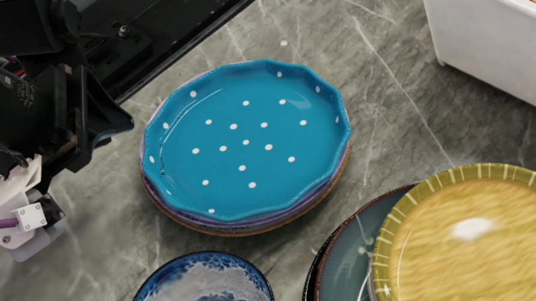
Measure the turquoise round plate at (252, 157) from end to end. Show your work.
Real size: about 19.6 cm
Opposite edges: (142, 169), (345, 113)
Size in pixels = sqrt((345 - 142)^2 + (169 - 113)^2) = 211 px
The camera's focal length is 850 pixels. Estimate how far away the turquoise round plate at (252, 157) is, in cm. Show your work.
Depth = focal length * real size / size in pixels = 850 * 19.6 / 211 = 79.0 cm
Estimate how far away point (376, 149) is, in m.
0.833
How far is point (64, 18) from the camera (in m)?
0.796
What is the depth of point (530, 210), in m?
0.697
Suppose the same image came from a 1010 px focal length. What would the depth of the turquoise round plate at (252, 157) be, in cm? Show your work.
Depth = focal length * real size / size in pixels = 1010 * 19.6 / 211 = 93.8 cm
